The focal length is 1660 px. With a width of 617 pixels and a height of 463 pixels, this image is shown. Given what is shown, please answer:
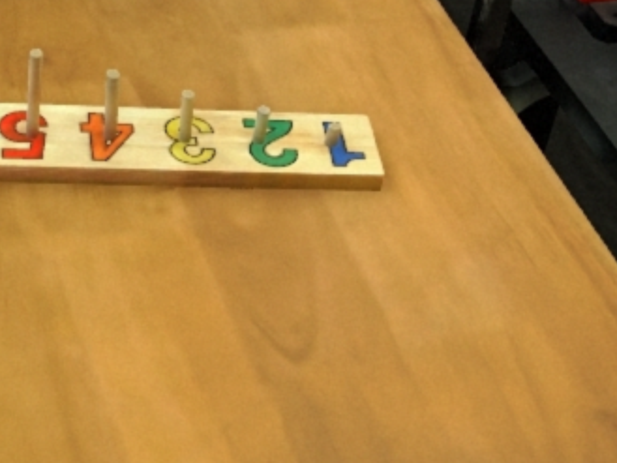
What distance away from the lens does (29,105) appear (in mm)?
866

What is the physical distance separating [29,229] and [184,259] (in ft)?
0.264

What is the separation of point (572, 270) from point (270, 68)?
22.3cm

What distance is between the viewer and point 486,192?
3.030ft

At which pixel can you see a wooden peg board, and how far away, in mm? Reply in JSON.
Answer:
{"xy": [235, 150], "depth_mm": 898}

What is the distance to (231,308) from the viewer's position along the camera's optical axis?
2.695ft

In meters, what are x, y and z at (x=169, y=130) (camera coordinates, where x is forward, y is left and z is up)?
(0.903, 0.075, 0.055)

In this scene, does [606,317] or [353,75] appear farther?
[353,75]

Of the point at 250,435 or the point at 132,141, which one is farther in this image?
the point at 132,141

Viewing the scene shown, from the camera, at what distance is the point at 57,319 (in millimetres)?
797

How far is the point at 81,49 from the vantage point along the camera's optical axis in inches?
38.05

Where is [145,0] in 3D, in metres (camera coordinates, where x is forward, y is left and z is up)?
(1.015, 0.099, 0.140)

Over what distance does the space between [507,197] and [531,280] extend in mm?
67

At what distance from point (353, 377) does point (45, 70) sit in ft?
0.913

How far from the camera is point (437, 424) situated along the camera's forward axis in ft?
2.569

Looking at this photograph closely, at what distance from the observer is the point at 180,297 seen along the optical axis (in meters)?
0.822

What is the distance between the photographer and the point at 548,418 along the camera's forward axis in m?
0.797
